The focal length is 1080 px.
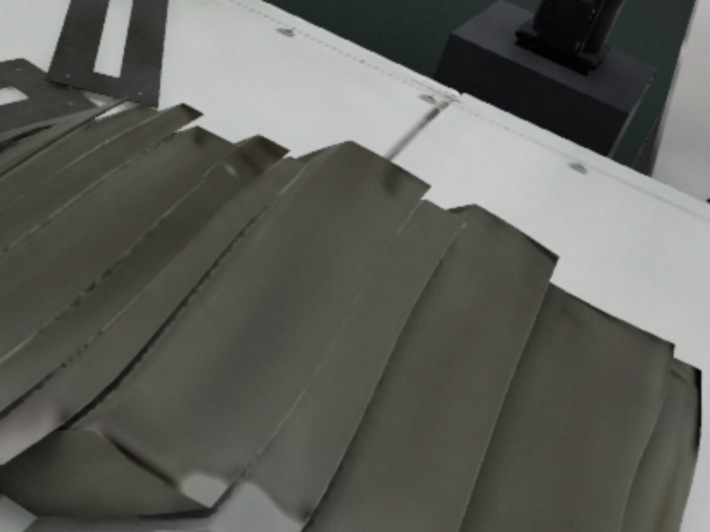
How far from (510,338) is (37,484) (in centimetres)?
17.7

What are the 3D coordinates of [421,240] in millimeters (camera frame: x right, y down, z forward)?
(25, -10, 418)

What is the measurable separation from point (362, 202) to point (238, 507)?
175 mm

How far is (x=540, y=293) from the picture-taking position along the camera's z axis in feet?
1.390

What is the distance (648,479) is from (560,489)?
4.8cm

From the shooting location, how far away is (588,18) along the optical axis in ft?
2.579

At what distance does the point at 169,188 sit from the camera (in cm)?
39.7

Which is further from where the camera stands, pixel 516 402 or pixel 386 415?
pixel 516 402

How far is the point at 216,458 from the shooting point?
28.9 cm

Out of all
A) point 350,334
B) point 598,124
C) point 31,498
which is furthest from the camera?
point 598,124

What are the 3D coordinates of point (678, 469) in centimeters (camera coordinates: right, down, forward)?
(11.4, 7.2, 38.2)

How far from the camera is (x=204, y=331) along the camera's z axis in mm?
331

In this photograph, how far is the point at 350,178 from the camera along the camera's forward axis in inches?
17.10

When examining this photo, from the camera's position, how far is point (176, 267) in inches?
14.20

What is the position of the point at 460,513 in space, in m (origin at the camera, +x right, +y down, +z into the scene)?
(0.030, 0.071, 0.307)

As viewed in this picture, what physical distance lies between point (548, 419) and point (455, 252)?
84mm

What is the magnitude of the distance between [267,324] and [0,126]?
19.4 cm

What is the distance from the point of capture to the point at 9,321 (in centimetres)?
31.3

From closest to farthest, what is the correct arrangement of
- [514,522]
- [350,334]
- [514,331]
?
1. [514,522]
2. [350,334]
3. [514,331]

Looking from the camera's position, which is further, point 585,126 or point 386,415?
point 585,126

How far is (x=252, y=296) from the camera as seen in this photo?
353 millimetres

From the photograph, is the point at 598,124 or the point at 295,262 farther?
the point at 598,124

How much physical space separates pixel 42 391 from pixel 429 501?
0.114 meters
